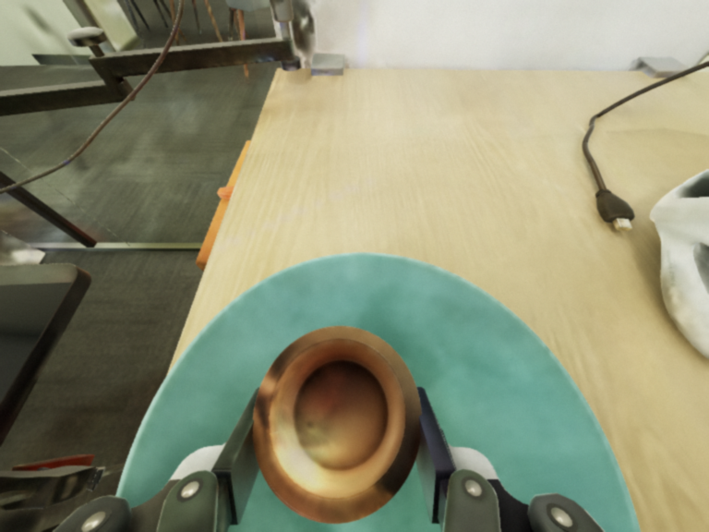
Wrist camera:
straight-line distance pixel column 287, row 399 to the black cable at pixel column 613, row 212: 310 millimetres
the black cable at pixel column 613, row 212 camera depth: 225 millimetres
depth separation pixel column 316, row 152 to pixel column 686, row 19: 94 millimetres
